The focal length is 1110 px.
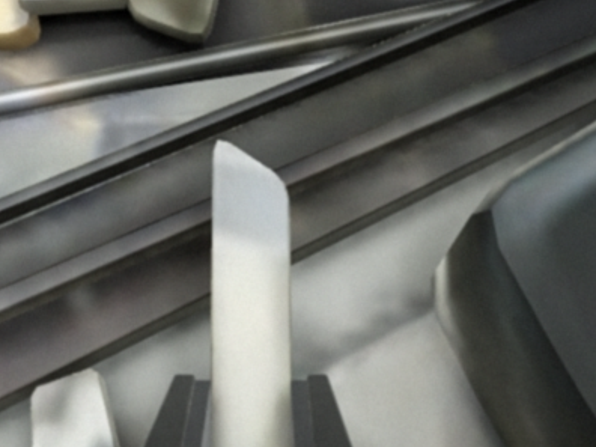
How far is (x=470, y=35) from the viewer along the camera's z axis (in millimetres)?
304

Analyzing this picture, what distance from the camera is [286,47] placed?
30.9 centimetres

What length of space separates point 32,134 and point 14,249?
39 mm

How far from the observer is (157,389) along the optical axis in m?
0.28

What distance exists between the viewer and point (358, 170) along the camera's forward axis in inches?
11.47

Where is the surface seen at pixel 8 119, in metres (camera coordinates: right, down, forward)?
(-0.081, -0.029, 0.305)

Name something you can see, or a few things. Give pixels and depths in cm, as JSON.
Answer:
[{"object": "dark grey rail strip", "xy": [334, 154], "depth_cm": 27.6}]

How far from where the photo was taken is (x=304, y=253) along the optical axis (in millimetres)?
291

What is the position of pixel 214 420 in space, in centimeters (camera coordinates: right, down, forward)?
(-1.6, 3.7, 21.3)

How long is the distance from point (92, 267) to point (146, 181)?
36 millimetres

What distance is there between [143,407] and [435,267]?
3.33 inches

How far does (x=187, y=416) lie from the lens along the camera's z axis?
0.19 m

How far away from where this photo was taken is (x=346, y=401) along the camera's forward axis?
287mm

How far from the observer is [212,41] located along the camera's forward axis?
1.038ft

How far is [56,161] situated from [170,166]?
35 mm
